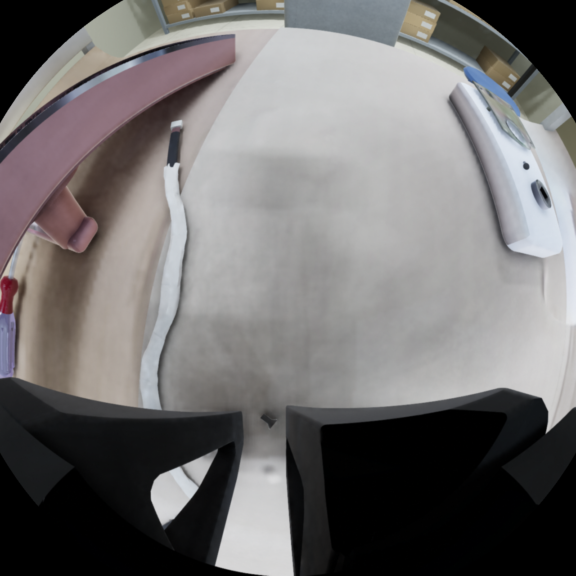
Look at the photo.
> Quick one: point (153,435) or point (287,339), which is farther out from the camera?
Point (287,339).
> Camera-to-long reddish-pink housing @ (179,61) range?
7.1 centimeters.
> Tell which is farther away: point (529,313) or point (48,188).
Point (529,313).
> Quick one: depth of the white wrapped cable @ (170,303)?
8.6 centimeters.
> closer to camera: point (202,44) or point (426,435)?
Point (426,435).
